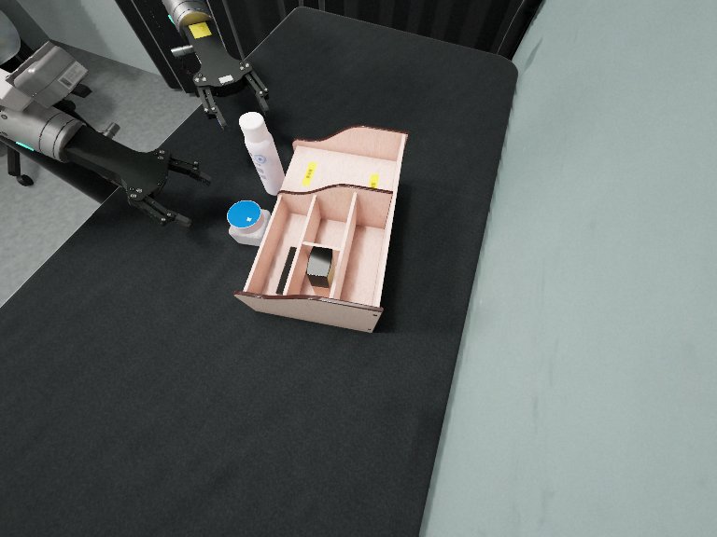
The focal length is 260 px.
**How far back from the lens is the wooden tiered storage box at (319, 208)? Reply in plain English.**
Around 40.9 cm.

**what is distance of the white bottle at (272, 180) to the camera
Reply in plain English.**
Estimated at 46.4 cm.

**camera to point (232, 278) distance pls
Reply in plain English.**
It's roughly 43.7 cm from the lens.

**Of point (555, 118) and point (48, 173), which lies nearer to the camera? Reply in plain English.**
Point (555, 118) is in front.

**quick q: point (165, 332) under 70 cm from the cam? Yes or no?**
Yes

